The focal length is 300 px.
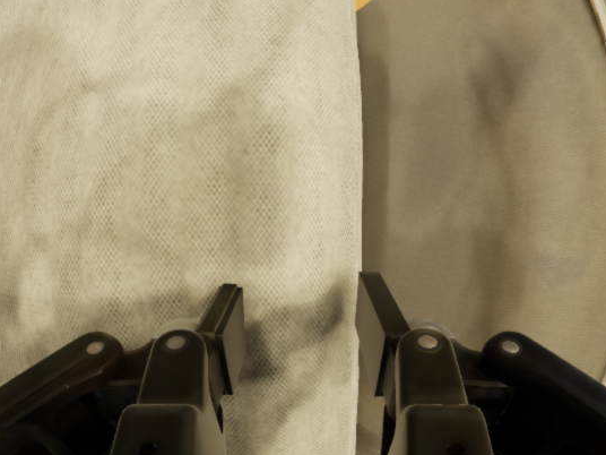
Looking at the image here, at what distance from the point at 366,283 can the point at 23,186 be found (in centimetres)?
12.5

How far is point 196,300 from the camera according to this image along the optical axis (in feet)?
0.290

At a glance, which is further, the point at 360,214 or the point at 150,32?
the point at 360,214

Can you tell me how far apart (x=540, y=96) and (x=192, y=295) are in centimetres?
32.8

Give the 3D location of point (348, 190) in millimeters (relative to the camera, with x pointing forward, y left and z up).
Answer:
(112, -17, 14)

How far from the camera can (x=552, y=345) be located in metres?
0.204

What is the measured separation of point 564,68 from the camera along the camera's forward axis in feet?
0.588

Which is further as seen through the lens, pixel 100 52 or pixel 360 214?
pixel 360 214

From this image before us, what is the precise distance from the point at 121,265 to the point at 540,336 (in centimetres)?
33.4

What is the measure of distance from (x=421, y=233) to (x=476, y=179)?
0.103 meters

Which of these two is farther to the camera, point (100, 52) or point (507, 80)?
point (507, 80)

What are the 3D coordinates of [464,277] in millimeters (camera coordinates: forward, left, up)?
(304, -183, -57)

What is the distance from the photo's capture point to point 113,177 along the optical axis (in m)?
0.076

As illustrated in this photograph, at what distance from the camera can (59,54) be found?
7.2 cm

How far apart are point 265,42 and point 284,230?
2.38 inches

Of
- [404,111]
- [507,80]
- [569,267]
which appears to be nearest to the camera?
[569,267]

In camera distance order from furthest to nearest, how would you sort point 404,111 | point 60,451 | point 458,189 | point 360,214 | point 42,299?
point 404,111, point 458,189, point 360,214, point 42,299, point 60,451

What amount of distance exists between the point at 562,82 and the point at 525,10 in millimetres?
94

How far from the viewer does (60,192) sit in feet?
0.244

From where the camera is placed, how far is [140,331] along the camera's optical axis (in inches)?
3.22

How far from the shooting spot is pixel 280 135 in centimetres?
8.6

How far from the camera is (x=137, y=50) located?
0.249 feet

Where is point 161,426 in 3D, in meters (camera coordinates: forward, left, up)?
(0.031, 0.019, -0.026)
